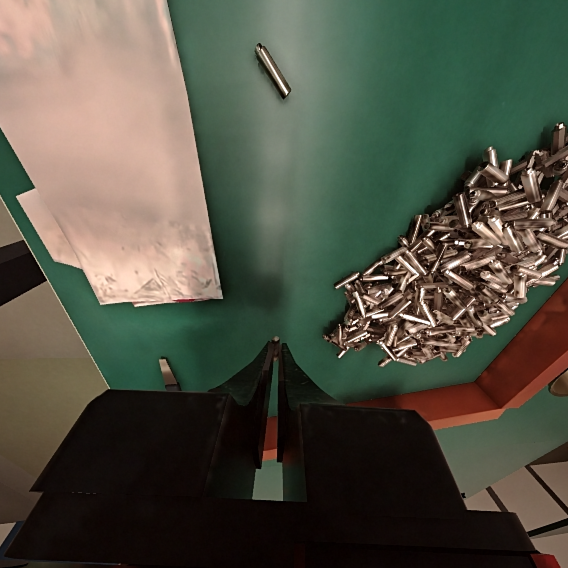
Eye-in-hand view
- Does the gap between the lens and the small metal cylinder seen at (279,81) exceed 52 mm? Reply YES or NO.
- YES
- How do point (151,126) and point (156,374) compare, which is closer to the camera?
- point (151,126)
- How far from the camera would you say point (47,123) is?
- 104 mm
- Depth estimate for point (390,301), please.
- 153 mm
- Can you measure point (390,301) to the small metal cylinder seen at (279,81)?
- 145 mm
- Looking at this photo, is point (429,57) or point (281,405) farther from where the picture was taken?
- point (429,57)
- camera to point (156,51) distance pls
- 98 mm
